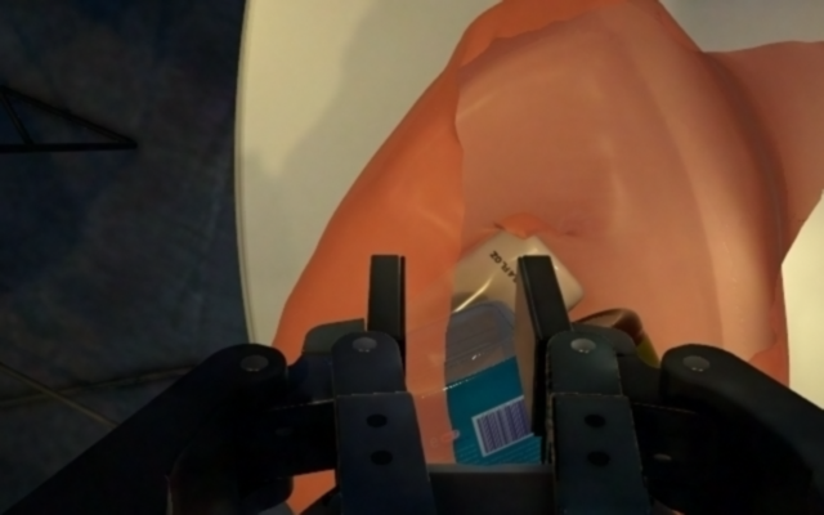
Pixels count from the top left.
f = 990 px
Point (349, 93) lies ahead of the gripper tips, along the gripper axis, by 20.2cm.
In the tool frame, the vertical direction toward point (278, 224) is down.
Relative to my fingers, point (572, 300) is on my right.
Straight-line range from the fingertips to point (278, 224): 20.5cm.
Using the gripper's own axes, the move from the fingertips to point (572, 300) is 5.2cm right, 7.8cm down and 15.2cm forward.
